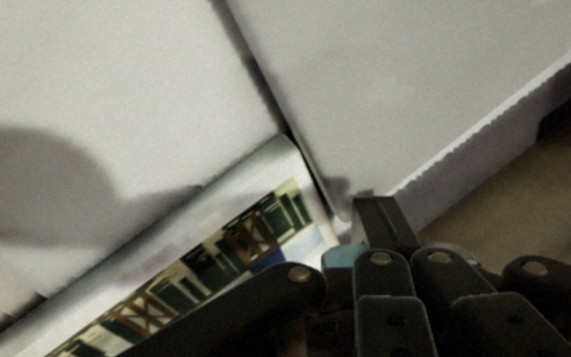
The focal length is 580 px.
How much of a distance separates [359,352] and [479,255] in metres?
0.150

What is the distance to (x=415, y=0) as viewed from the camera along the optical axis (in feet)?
0.409

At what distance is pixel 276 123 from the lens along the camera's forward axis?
0.458ft

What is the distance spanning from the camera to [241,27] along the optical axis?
109 millimetres

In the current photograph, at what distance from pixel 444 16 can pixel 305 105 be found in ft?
0.131

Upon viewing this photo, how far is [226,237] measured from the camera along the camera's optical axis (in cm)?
14.2

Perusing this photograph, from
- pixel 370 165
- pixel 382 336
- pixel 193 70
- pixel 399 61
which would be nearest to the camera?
pixel 382 336

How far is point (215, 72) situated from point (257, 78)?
1.1cm

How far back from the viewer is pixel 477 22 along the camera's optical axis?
0.143m

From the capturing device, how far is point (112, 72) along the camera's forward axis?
105 mm

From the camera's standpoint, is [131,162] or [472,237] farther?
[472,237]

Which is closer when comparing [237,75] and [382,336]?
[382,336]

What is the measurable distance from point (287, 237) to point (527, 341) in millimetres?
80

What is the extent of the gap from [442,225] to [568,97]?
0.070 meters

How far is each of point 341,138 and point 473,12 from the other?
0.044 metres

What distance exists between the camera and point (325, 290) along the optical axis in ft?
0.377

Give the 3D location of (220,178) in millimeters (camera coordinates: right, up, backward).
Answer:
(-16, 0, -137)

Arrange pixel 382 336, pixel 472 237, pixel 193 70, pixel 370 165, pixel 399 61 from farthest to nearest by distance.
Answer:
pixel 472 237 → pixel 370 165 → pixel 399 61 → pixel 193 70 → pixel 382 336

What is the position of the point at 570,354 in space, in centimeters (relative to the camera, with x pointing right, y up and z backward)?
(4.2, -2.6, -8.5)

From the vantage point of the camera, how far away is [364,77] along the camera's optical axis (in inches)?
5.20

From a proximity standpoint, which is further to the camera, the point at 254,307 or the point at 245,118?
the point at 245,118

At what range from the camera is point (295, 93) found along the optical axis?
0.402 feet

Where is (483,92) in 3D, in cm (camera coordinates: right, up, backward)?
(5.8, 2.5, -16.8)
